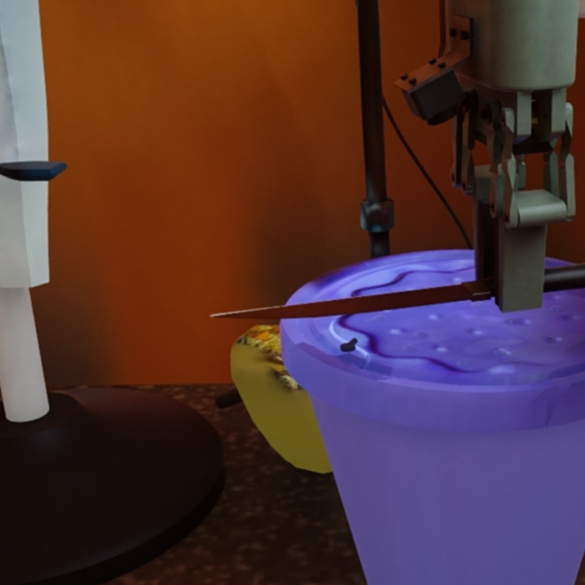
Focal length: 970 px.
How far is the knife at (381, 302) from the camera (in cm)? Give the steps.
Actual size: about 12.1 cm
Opposite edges: (263, 319), (494, 287)
Apparent size = sqrt((494 - 263)^2 + (319 - 287)^2) = 233 px
Depth = focal length * actual size / apparent size = 970 * 12.1 / 233 = 50.4 cm
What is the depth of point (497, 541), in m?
0.551
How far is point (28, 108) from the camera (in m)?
0.653
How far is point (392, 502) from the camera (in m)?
0.552
